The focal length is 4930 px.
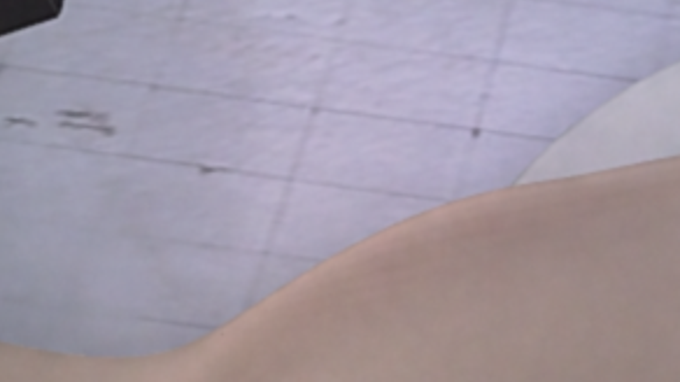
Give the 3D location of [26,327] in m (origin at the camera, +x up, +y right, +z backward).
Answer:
(-0.018, -0.042, -0.663)

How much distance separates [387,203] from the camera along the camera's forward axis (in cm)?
69.2

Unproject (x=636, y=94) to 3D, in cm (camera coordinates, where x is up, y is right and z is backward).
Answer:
(1.4, 4.2, -69.5)

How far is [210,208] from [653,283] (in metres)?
0.086

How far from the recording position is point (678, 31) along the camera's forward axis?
0.735 meters

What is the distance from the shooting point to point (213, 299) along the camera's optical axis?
67.0 centimetres

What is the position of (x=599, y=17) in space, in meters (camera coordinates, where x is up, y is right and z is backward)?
(0.026, 0.039, -0.738)

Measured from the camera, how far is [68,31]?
28.63 inches

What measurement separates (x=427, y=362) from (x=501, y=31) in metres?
0.110

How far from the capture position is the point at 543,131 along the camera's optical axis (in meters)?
0.710

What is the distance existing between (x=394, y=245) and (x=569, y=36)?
0.097 m

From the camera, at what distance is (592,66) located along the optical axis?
2.381ft

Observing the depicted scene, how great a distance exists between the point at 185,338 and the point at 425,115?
0.068 m

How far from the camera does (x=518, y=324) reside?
632 millimetres

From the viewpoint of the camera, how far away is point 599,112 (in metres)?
0.690

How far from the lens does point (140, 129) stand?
2.315 feet
